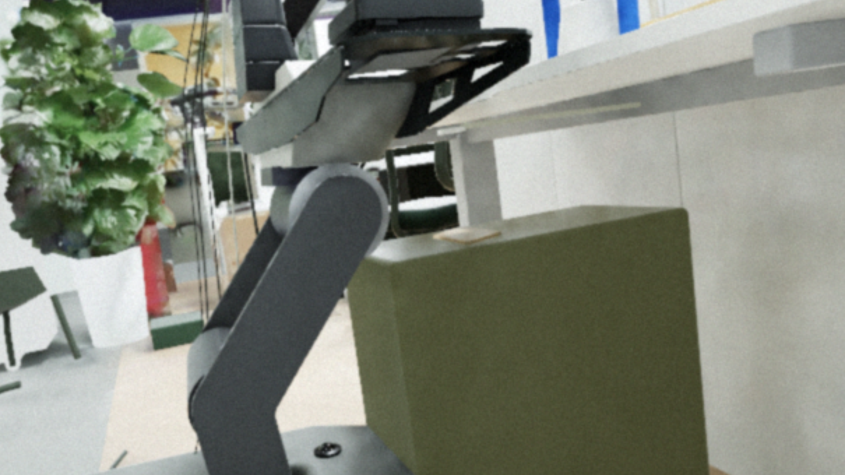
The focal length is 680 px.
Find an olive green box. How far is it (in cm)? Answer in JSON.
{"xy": [488, 365], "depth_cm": 88.8}
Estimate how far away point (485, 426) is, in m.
0.894
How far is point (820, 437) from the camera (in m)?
1.082
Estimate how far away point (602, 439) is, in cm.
94.3
